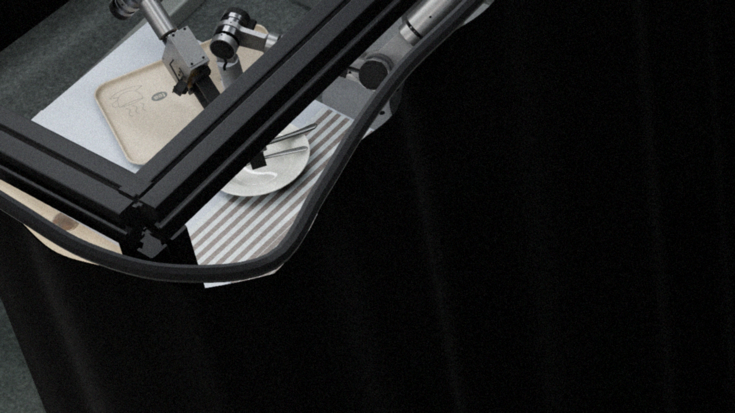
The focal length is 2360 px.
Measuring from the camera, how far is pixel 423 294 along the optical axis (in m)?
2.939

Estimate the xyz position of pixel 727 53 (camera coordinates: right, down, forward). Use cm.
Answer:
(51.8, -22.1, 339.7)

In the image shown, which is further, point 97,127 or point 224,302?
point 97,127

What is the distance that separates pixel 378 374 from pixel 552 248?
43.3 centimetres

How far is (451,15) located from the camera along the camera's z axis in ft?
9.170

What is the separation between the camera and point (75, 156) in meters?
2.734

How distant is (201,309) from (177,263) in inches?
5.73

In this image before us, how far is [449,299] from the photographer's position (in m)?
3.065

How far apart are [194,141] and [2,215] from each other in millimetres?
237

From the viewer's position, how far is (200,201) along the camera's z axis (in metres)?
2.720

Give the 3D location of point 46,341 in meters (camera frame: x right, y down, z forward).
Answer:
(-0.392, 0.165, 2.884)

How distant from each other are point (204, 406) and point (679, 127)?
97.4 centimetres

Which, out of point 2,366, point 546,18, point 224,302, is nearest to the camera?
point 224,302

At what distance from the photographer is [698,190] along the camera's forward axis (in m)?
3.509

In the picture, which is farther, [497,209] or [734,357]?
[734,357]

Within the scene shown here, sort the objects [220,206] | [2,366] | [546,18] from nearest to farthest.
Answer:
[546,18] < [220,206] < [2,366]

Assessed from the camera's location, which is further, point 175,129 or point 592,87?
point 175,129

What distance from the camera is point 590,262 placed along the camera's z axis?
336.6 centimetres

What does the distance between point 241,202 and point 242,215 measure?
0.037m

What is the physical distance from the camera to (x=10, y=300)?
2880 millimetres

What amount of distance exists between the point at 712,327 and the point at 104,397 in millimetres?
1246

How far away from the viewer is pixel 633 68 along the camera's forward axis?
3189mm

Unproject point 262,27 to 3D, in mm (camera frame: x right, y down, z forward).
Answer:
(-217, -369, 4861)
